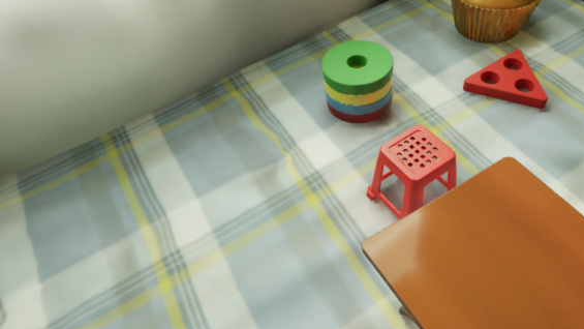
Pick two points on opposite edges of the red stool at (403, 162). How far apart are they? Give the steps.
True size ≈ 3.2 cm
Edge pixels: (390, 140), (423, 195)
Apparent size = √((423 - 390)² + (195 - 140)²) = 64 px
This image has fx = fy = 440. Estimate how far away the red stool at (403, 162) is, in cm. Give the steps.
Depth = focal length · true size / apparent size = 440 · 3.2 / 64 = 22.0 cm
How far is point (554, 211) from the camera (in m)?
0.152
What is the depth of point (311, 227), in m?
0.240
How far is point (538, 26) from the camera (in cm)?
33.8
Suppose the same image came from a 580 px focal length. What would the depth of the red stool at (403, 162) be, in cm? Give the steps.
Depth = focal length · true size / apparent size = 580 · 3.2 / 64 = 29.0 cm
